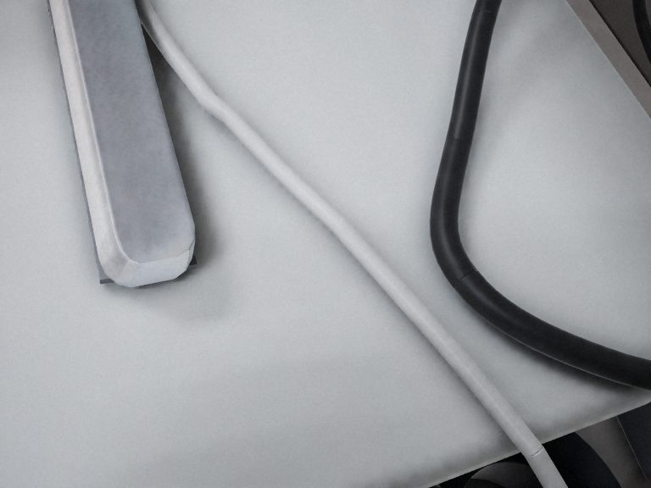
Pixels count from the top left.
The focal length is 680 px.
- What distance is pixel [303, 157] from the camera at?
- 0.145 m
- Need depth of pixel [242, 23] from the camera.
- 0.161 m
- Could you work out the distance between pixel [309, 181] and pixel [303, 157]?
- 0.006 m
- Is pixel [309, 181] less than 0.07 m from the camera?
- No
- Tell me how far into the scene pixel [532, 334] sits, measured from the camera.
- 0.129 m
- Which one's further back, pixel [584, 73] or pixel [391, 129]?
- Pixel [584, 73]
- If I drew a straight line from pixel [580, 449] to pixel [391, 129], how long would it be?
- 0.093 m
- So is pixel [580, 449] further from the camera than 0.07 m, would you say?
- Yes
